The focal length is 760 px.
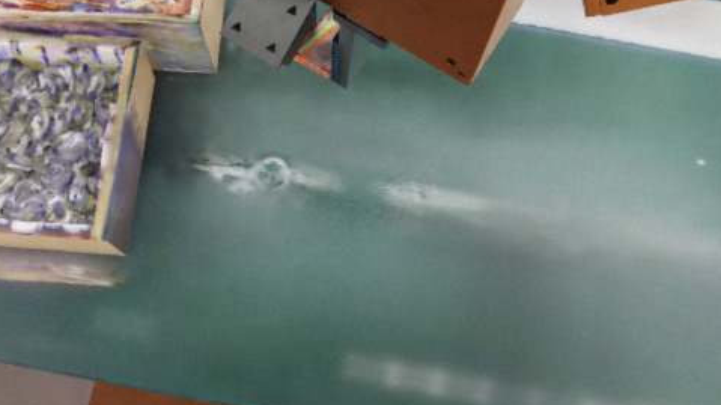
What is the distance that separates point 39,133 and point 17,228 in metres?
0.068

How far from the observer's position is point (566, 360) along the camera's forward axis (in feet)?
1.552

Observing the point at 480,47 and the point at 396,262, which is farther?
the point at 396,262

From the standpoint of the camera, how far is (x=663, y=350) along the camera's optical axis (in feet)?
1.564

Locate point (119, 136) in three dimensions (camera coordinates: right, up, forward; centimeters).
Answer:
(-14.5, 4.0, 45.2)

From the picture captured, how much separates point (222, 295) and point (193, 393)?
62 mm

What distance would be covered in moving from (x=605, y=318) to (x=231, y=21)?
0.315m

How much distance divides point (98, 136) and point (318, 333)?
185 mm

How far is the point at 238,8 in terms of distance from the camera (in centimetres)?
28.9

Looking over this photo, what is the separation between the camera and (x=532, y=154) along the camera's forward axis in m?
0.511

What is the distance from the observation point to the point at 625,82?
52.8cm

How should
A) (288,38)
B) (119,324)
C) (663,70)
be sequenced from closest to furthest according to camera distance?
(288,38) → (119,324) → (663,70)

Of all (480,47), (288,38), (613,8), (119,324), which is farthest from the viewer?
(119,324)

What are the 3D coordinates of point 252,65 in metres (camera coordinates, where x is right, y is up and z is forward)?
(-0.075, 0.095, 0.524)

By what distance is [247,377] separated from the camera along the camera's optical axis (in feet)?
1.525

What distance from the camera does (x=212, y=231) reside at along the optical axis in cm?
49.0

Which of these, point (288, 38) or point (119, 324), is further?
point (119, 324)

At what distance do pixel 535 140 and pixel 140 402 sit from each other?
0.643m

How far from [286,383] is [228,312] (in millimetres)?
58

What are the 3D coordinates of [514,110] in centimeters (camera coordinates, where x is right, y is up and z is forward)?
(10.5, 6.3, 52.0)

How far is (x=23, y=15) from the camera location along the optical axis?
453 millimetres

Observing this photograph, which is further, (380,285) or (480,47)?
(380,285)

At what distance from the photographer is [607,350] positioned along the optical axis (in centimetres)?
47.6
